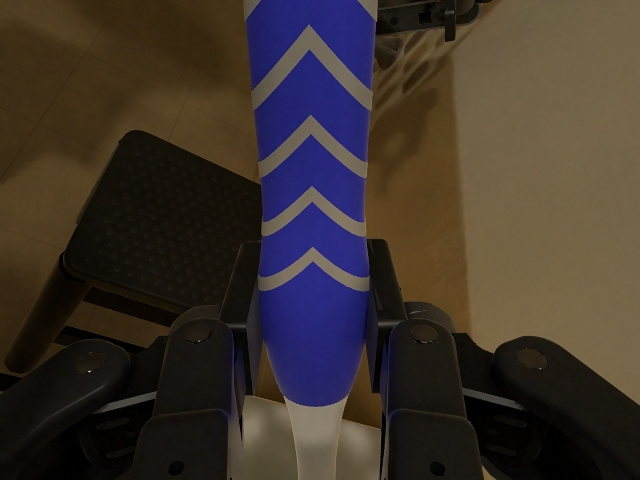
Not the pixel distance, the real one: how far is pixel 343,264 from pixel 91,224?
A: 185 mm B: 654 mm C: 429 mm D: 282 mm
B
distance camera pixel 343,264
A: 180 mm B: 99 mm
B
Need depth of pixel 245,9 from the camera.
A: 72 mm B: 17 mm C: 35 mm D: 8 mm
A
